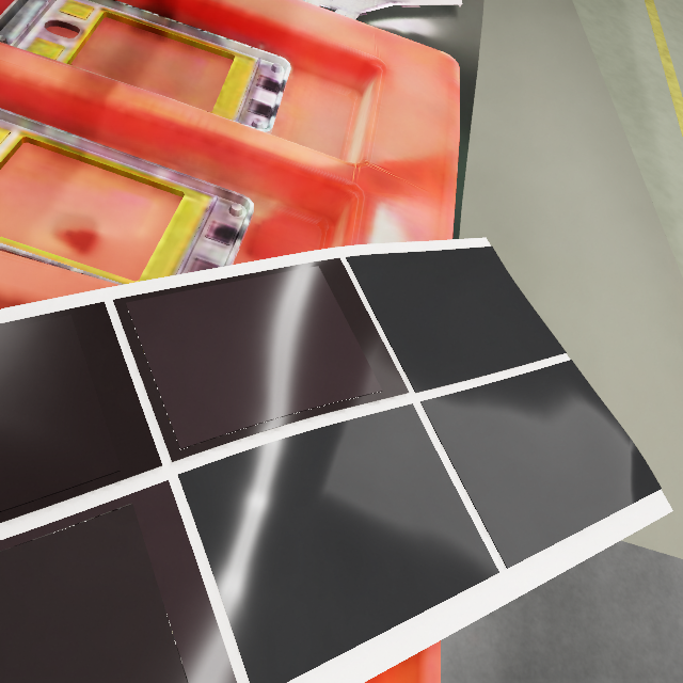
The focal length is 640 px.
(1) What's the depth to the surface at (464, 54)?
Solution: 15.3 inches.
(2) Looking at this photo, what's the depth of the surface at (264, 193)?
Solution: 8.0 inches.
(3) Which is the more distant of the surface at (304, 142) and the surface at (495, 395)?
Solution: The surface at (304, 142).
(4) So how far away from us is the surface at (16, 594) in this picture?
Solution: 4.2 inches.
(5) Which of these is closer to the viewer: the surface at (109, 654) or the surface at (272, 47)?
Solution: The surface at (109, 654).
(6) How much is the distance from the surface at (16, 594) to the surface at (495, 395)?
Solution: 4.4 inches.
